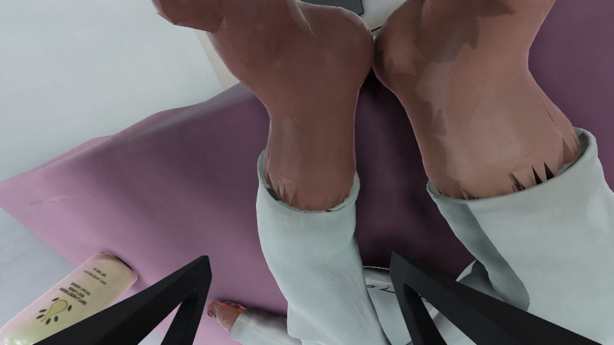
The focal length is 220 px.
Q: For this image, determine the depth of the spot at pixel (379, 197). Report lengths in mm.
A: ~144 millimeters
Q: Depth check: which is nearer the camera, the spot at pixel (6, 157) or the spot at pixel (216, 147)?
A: the spot at pixel (216, 147)
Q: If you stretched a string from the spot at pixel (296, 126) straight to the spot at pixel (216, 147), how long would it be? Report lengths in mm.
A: ~104 millimeters
